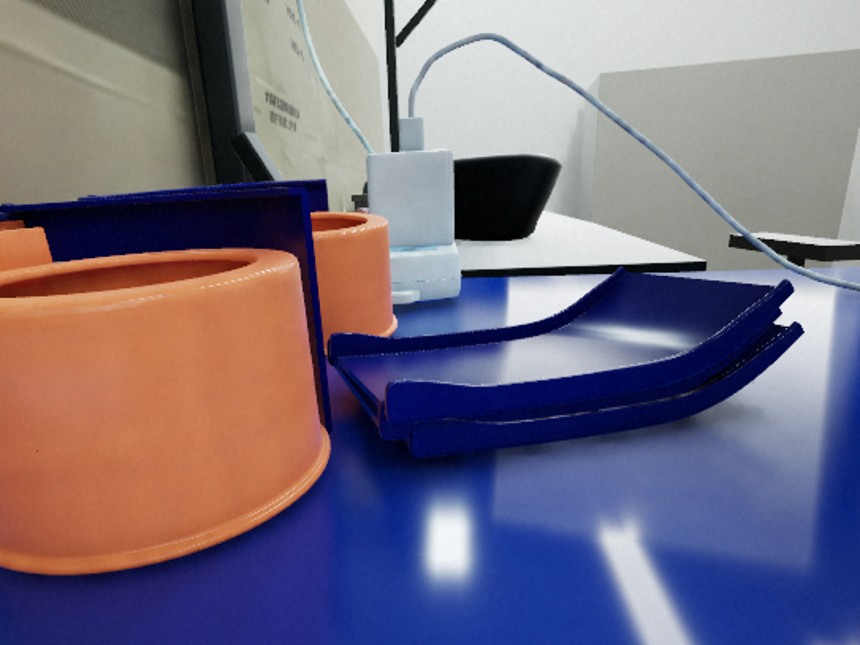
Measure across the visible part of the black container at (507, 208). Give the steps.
Real span ≈ 10.3 cm
Endpoints: (507, 154), (507, 240)
Span in the image = 240 − 154 = 86 px
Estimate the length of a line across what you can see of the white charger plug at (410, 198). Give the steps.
Real span ≈ 7.0 cm
Endpoints: (407, 117), (412, 246)
Span in the image = √((412 − 407)² + (246 − 117)²) = 129 px
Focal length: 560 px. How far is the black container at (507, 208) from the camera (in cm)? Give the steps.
Depth = focal length × real span / span in the image = 560 × 10.3 / 86 = 67.1 cm
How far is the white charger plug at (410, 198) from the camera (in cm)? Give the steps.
Depth = focal length × real span / span in the image = 560 × 7.0 / 129 = 30.4 cm
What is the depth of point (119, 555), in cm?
9.9
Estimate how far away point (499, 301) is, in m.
0.313
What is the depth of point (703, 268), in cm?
44.3
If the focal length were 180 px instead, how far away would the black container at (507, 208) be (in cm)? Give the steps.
Depth = focal length × real span / span in the image = 180 × 10.3 / 86 = 21.6 cm
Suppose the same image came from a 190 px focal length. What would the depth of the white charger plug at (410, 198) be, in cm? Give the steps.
Depth = focal length × real span / span in the image = 190 × 7.0 / 129 = 10.3 cm
